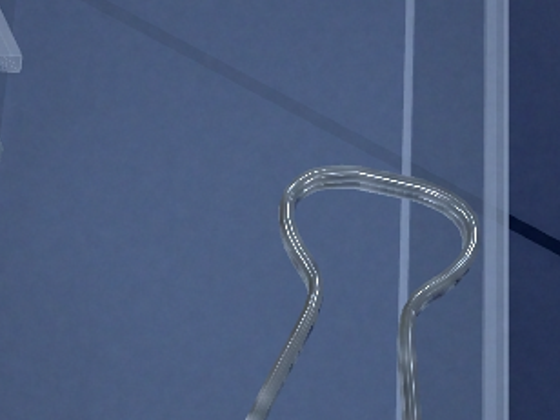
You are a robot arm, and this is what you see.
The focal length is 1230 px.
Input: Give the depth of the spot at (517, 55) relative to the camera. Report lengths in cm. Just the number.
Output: 20.5
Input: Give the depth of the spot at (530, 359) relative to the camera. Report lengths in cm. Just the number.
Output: 18.9
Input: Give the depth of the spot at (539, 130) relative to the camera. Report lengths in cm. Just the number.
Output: 20.1
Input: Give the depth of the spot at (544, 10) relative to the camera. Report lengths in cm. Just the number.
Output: 20.7
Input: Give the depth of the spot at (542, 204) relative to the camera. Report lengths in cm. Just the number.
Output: 19.7
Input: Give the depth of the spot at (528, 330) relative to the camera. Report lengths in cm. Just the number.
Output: 19.1
